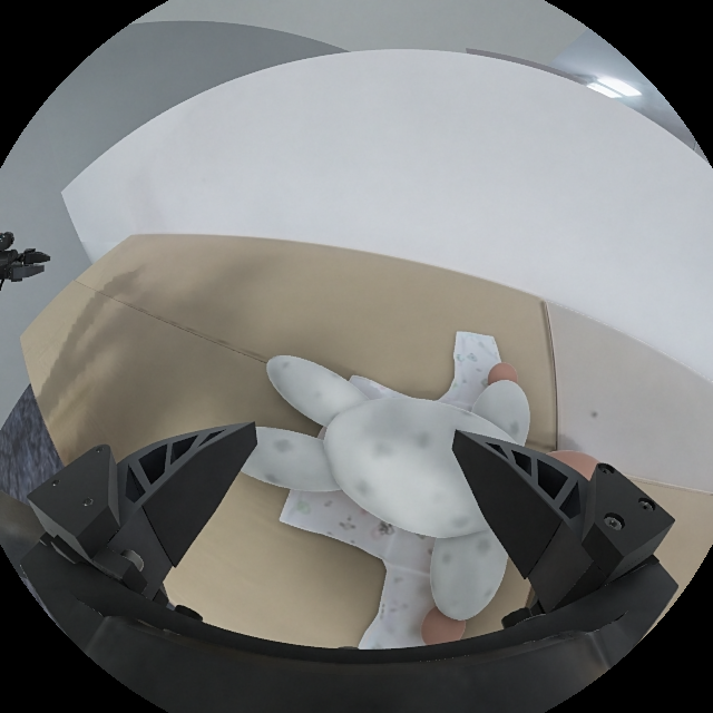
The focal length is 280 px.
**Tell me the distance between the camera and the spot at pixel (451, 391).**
Its depth is about 15.5 in.

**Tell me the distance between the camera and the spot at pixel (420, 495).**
Its depth is about 8.6 in.

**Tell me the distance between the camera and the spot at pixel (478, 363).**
Its depth is about 16.8 in.

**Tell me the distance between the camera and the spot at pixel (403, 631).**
Its depth is about 7.6 in.

